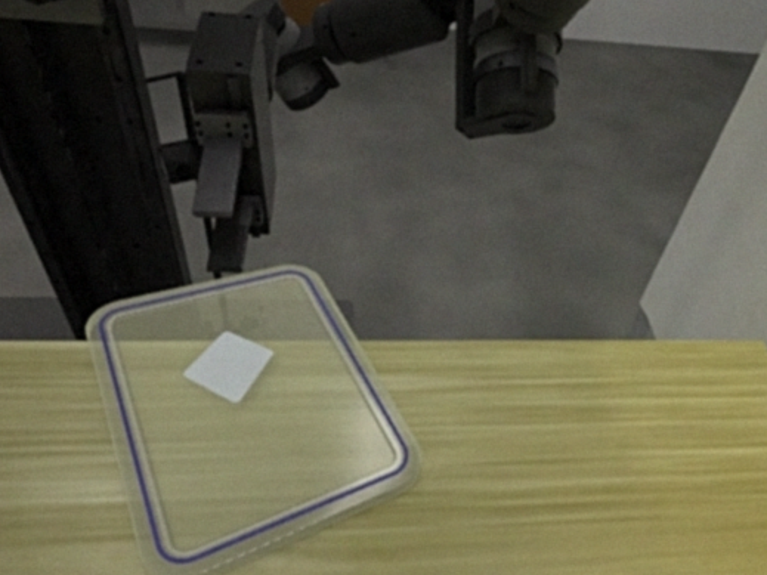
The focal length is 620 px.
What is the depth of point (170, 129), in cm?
189.2
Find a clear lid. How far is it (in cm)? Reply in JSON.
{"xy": [254, 367], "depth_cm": 37.6}
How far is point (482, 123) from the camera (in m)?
0.514
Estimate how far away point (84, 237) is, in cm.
69.1
